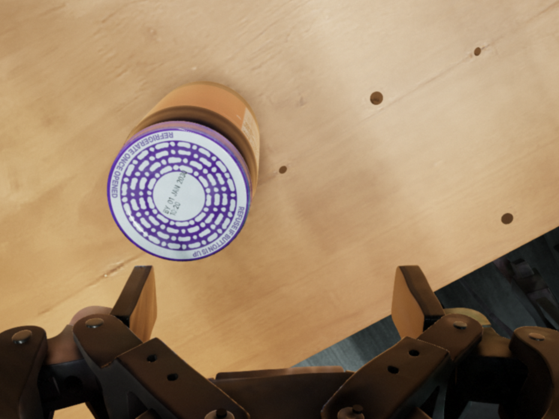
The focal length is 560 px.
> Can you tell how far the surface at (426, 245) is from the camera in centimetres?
41.1 centimetres
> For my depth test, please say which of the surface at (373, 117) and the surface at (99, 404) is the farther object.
The surface at (373, 117)
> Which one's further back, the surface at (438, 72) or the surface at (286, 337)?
The surface at (286, 337)
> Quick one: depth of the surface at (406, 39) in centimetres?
36.0 centimetres
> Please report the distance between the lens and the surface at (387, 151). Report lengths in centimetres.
38.6 centimetres
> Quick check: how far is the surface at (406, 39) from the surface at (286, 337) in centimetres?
23.5 centimetres
